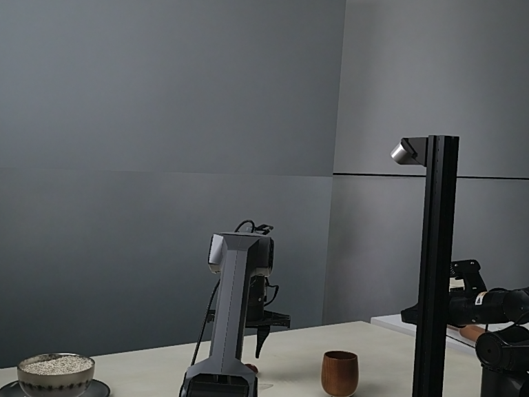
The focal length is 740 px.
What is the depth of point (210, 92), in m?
2.054
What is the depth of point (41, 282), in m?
1.856
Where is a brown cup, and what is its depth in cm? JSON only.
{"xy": [344, 366], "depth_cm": 142.5}
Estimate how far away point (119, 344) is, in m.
1.986
